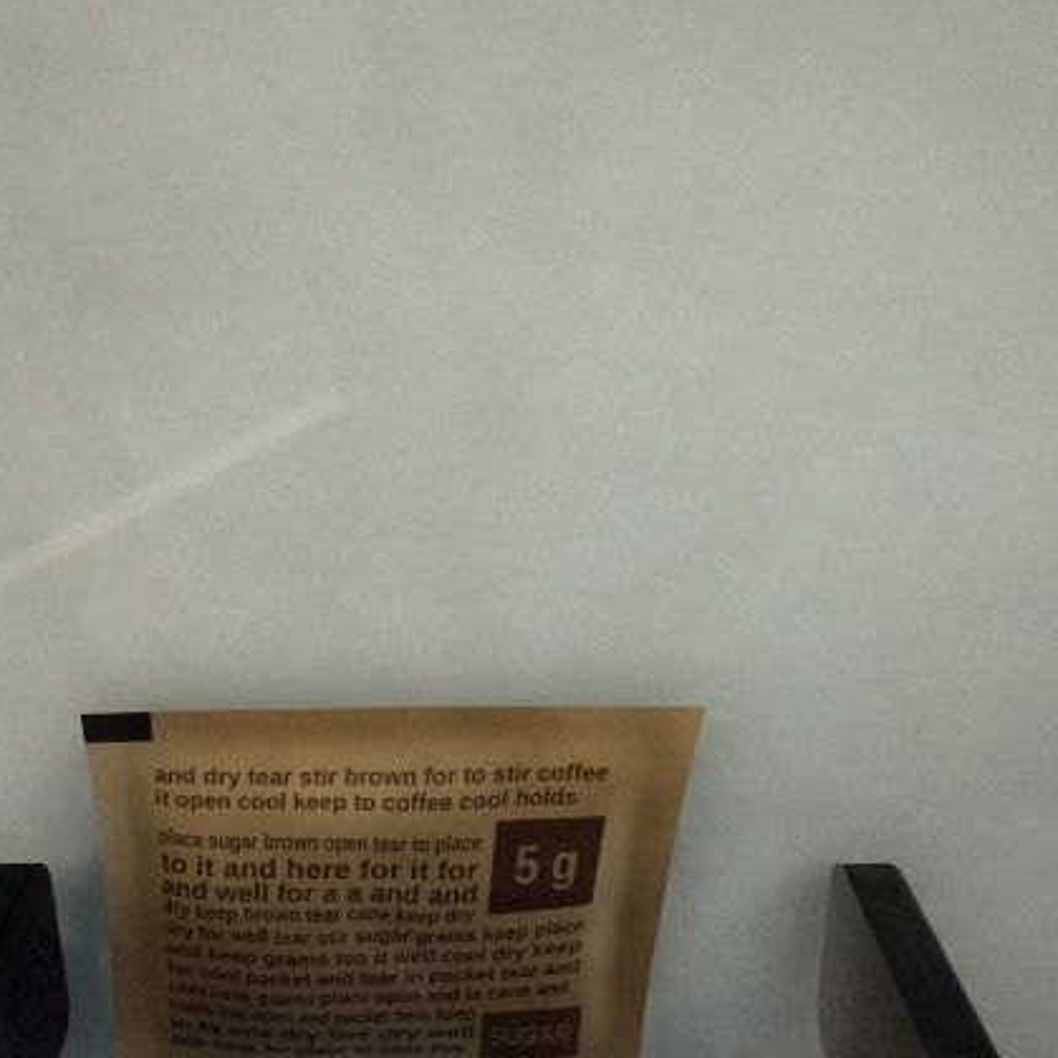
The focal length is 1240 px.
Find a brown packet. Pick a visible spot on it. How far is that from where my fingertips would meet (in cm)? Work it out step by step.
Where the fingertips would meet: at (442, 876), depth: about 13.7 cm
Brown packet: at (382, 862), depth: about 13.4 cm
Ahead = object depth - fingertip depth = 13.4 - 13.7 = -0.3 cm
Right of the fingertips: about -0.6 cm
Down from the fingertips: about -0.2 cm
Distance = sqrt(ahead^2 + right^2 + down^2) = sqrt((-0.3)^2 + (-0.6)^2 + (-0.2)^2) = 0.7 cm
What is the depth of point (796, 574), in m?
0.13
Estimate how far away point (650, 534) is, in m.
0.13
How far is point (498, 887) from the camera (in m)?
0.14
